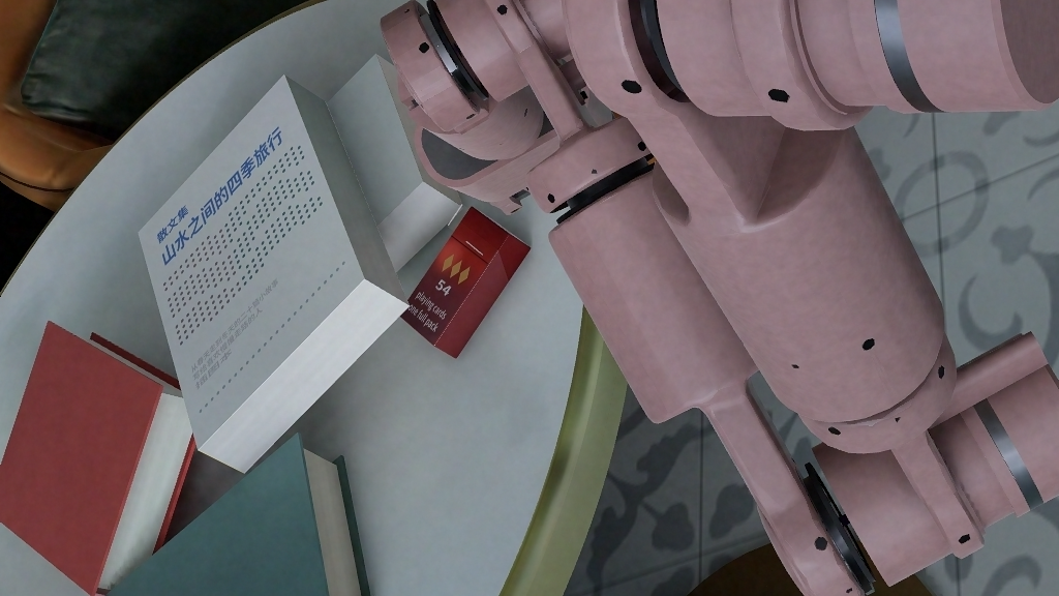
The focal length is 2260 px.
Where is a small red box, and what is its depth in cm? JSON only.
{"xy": [471, 254], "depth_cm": 147.5}
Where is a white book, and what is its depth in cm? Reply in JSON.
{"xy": [266, 324], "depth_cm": 149.7}
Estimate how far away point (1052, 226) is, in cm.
213.8
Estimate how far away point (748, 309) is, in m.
0.80
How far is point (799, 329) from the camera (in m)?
0.80
